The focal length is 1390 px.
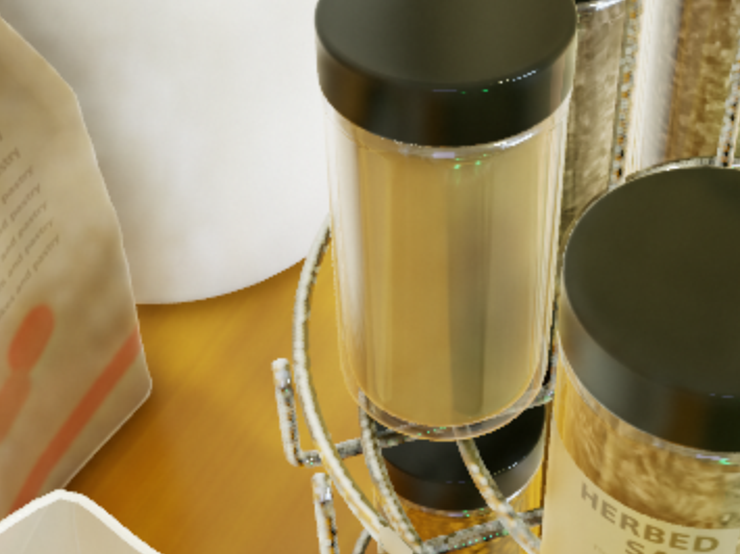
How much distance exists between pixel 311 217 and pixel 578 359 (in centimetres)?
33.8

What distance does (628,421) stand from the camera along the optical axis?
0.183 metres

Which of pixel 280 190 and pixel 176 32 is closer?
pixel 176 32

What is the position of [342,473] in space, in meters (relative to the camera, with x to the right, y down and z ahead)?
(-0.005, 0.035, 0.243)

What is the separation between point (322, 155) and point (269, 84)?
0.053m

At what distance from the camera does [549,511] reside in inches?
8.73

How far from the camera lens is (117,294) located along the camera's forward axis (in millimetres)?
450

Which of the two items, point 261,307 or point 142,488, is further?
point 261,307

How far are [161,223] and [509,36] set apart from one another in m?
0.277

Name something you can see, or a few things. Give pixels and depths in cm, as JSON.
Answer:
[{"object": "spice jar", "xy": [447, 323], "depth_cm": 25.1}, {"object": "wire spice rack", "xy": [401, 542], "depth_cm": 23.2}]

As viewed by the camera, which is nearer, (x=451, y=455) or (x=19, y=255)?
(x=451, y=455)

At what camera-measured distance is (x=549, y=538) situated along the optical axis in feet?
0.739

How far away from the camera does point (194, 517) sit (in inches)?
17.78

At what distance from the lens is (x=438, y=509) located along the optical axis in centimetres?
32.9

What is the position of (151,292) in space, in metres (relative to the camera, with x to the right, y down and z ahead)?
(-0.080, 0.006, 0.513)

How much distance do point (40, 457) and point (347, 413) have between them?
104mm

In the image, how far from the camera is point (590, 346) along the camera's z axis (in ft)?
0.595

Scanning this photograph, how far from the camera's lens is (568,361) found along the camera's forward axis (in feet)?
0.627
